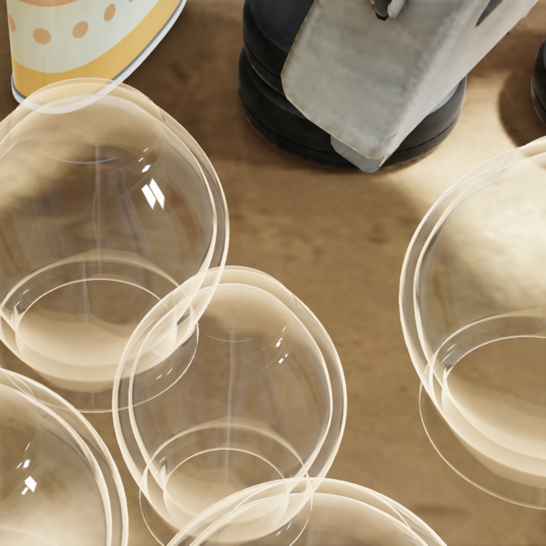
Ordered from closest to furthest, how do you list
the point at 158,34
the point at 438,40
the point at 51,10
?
the point at 438,40, the point at 51,10, the point at 158,34

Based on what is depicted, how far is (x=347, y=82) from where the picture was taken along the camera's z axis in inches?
16.05

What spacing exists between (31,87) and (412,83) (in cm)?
18.6

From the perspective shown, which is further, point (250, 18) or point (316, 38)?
point (250, 18)

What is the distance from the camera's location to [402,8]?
1.276 feet

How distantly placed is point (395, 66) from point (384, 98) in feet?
0.03

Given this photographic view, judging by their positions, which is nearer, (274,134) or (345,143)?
(345,143)

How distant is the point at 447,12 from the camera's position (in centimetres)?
38.4

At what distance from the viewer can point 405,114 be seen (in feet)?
1.34

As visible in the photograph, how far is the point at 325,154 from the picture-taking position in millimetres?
525

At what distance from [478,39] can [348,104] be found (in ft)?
0.14

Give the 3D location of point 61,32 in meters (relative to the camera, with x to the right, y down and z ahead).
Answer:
(-0.070, -0.079, 0.524)

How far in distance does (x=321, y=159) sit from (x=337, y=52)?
0.407 ft

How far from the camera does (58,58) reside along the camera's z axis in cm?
53.2

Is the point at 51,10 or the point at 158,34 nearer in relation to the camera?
the point at 51,10

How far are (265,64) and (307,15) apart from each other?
0.376ft

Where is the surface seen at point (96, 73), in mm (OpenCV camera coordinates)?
(-61, -69, 546)

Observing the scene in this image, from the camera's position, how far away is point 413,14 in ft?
1.27

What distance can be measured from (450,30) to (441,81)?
1.32 inches

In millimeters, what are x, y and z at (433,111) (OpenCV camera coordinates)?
(53, -54, 527)

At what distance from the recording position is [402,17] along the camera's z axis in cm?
39.0

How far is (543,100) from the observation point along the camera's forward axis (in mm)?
545

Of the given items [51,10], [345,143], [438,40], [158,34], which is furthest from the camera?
[158,34]
